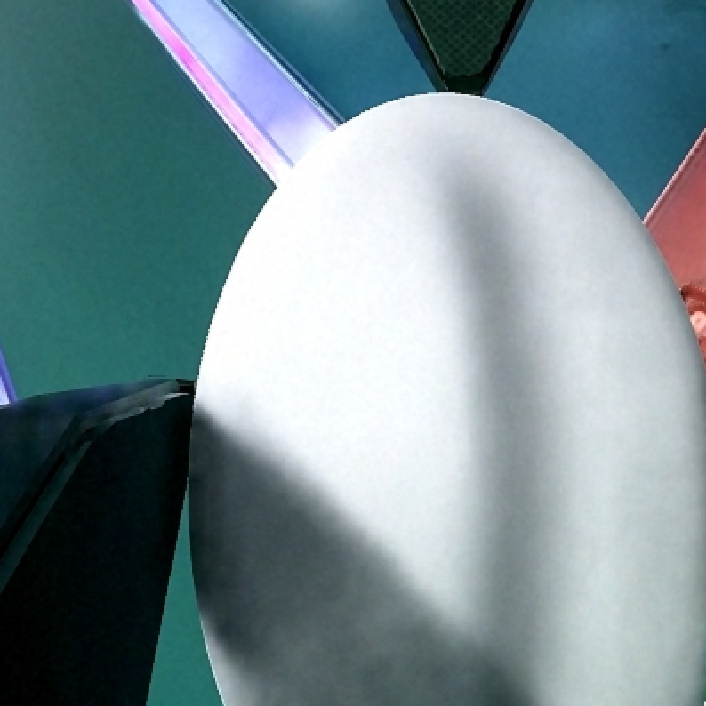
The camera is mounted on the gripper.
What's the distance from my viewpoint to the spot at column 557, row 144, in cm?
~8.4cm.

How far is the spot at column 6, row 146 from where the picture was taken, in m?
~0.625m.

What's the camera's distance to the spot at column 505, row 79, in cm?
~34.0cm.

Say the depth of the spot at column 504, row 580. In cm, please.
~7.1cm.

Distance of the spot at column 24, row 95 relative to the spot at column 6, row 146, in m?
~0.041m.

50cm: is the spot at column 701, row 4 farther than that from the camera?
No.

